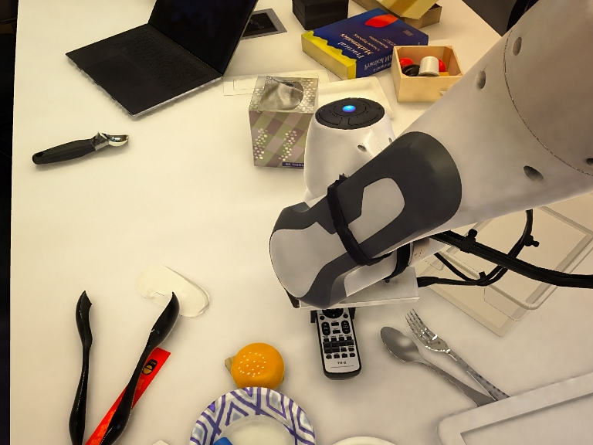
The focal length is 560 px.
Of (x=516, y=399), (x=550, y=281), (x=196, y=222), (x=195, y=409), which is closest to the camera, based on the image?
(x=550, y=281)

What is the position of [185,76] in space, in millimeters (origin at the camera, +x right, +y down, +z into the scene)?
(-252, -331, 1261)

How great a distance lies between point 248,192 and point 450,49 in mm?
583

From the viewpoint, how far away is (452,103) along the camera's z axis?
1.098 feet

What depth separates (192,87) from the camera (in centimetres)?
123.0

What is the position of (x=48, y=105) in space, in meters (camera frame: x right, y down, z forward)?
(-0.547, -0.258, 1.215)

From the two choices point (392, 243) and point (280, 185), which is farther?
point (280, 185)

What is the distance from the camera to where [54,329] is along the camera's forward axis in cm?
81.2

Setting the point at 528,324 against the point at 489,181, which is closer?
the point at 489,181

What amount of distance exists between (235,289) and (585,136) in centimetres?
65.0

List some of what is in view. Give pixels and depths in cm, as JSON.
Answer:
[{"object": "blue book", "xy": [348, 40], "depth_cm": 130.5}, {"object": "remote control", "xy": [335, 347], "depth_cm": 74.7}, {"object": "laptop", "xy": [179, 32], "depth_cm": 136.3}]

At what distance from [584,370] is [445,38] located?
0.911 metres

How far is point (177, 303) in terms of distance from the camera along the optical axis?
80.3 centimetres

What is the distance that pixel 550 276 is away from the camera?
371 millimetres

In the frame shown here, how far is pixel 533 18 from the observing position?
28.5 centimetres

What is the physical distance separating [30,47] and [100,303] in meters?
0.874

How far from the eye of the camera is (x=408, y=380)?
0.752 metres

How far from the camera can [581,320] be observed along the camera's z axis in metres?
0.816
